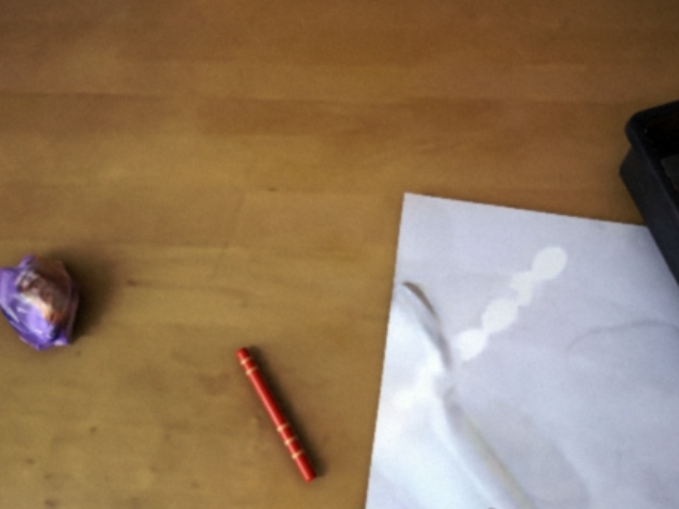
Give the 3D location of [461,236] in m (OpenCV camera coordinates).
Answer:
(0.078, -0.011, 0.390)

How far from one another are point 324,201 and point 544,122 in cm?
16.4

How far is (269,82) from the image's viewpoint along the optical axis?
0.43 m

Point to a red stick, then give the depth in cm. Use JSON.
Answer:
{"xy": [280, 416], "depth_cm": 34.5}

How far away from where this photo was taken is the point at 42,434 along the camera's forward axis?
1.130 feet

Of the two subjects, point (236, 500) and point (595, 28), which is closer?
point (236, 500)

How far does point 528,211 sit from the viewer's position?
0.40m

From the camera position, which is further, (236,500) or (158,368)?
(158,368)

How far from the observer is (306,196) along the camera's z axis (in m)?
0.40

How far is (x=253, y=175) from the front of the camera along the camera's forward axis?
40.3 centimetres

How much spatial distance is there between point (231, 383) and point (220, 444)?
0.04 metres

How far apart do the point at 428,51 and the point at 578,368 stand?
0.24 metres

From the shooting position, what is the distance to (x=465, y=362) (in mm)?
362

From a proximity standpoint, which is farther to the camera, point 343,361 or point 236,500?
point 343,361

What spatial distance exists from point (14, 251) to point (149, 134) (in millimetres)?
117

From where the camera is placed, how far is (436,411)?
349 millimetres

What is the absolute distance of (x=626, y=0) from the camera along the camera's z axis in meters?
0.46

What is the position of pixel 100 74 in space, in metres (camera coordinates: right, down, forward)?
(-0.172, -0.129, 0.427)
